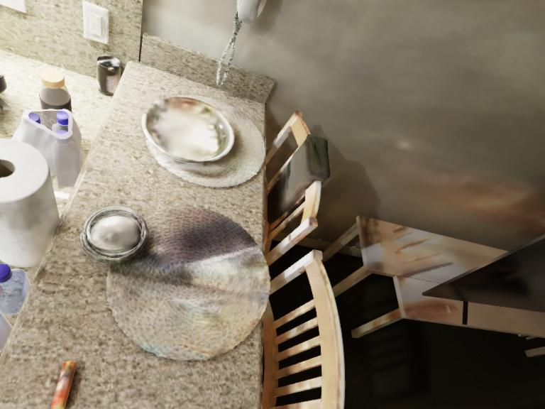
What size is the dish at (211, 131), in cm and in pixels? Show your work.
Physical size ≈ 27.4 cm
Opposite edges: (142, 129), (233, 129)
Size in the image = 233 - 142 = 91 px
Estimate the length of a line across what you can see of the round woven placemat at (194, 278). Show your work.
Physical size ≈ 37.8 cm
Opposite edges: (140, 347), (238, 224)
Size in the image = √((238 - 140)² + (347 - 224)²) = 157 px
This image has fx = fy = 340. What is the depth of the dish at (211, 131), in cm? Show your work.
Depth = focal length · physical size / size in the image = 340 · 27.4 / 91 = 102.4 cm
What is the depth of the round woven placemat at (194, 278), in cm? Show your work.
Depth = focal length · physical size / size in the image = 340 · 37.8 / 157 = 81.9 cm
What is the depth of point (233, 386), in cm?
72.6
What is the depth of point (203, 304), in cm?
79.1
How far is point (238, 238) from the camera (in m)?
0.923
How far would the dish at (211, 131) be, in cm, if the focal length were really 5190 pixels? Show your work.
Depth = focal length · physical size / size in the image = 5190 · 27.4 / 91 = 1562.7 cm
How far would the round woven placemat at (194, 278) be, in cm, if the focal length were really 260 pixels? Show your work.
Depth = focal length · physical size / size in the image = 260 · 37.8 / 157 = 62.6 cm
